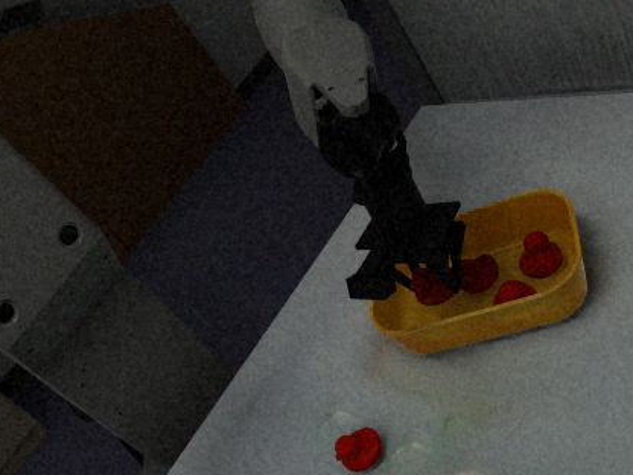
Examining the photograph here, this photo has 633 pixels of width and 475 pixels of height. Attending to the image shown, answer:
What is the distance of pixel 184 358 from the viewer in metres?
1.046

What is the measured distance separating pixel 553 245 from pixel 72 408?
1.300m

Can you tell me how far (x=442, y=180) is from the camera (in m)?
1.065

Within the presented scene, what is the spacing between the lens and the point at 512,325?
0.790 meters

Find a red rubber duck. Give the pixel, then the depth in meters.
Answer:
(359,452), 0.780 meters

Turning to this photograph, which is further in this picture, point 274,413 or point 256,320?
point 256,320

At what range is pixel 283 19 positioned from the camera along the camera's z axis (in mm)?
829

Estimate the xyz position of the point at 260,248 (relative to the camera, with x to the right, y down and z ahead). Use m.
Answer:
(-0.203, 0.043, 2.600)

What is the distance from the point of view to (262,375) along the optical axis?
3.236ft

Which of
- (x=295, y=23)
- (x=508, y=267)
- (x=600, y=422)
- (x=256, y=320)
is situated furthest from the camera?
(x=256, y=320)

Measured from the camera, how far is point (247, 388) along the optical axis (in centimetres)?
98.4

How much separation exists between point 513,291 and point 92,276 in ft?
1.680

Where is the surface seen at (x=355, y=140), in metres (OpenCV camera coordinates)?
(0.036, -0.091, 0.689)

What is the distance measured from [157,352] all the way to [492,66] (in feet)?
2.225

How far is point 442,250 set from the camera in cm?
75.1

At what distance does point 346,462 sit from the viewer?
2.583 feet

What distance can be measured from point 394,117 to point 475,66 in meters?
0.523

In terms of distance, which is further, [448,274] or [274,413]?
[274,413]
